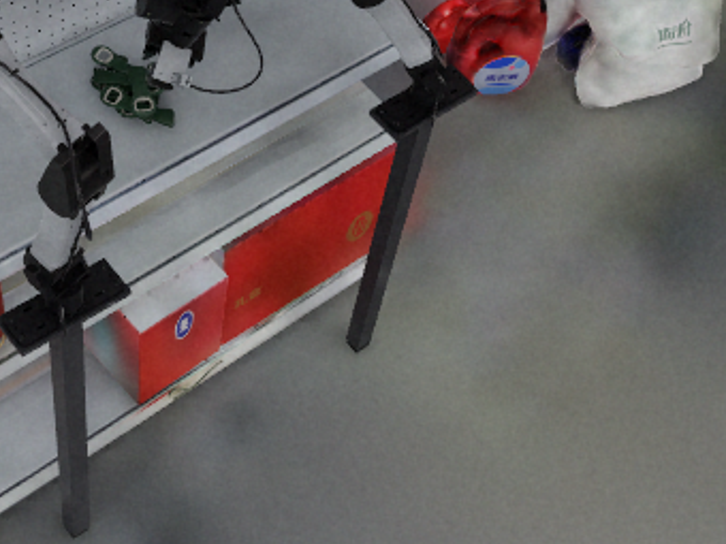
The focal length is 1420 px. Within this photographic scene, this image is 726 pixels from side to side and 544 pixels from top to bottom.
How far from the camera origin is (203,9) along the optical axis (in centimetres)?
232.0

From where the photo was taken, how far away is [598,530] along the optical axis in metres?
3.258

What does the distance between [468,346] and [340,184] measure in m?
0.658

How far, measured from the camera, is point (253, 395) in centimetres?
332.2

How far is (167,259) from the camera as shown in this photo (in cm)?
278.8

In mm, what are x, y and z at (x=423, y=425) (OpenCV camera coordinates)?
(143, 361, 3343)

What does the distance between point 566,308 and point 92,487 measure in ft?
4.125

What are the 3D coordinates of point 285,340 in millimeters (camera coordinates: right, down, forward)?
(-187, 164, 3418)

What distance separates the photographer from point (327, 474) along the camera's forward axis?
3237 millimetres

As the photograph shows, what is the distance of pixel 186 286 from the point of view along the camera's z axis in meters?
2.890

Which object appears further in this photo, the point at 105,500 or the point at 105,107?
the point at 105,500

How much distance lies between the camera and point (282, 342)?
11.199 feet

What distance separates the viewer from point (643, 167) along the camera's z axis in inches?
153.02

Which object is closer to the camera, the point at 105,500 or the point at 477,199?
the point at 105,500

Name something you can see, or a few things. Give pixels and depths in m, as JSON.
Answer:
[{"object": "red jug", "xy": [517, 33], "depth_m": 3.753}, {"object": "full white sack", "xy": [656, 30], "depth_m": 3.858}]

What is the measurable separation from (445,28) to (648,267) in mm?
876

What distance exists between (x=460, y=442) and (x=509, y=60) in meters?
1.096

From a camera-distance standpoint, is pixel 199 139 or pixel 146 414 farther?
pixel 146 414
